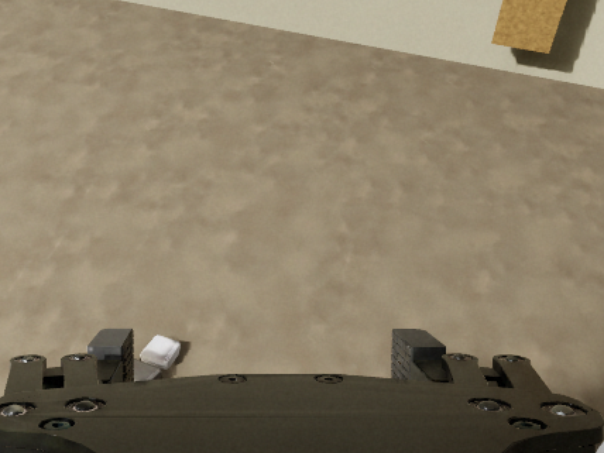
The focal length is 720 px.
Which is closer to where the photo was taken from, the point at (498, 359) or the point at (157, 445)?
Answer:
The point at (157, 445).
Could you estimate how far the point at (429, 400) is from the camera? Roughly is fine.
Answer:
4 inches.
What's the distance from my viewpoint to the point at (436, 357)? Roughly is fine.
Answer:
6 inches.
Quick one: depth of the point at (401, 418)? Roughly is fine.
Answer:
4 inches.
camera to the point at (349, 432) distance pls
Roughly is fine.
Answer:
4 inches.
Depth estimate for the point at (425, 359), please. Roughly is fine.
Answer:
6 inches.
Checking: how far is the point at (498, 359) from the point at (401, 418)? Roughly is fine.
Answer:
2 inches.
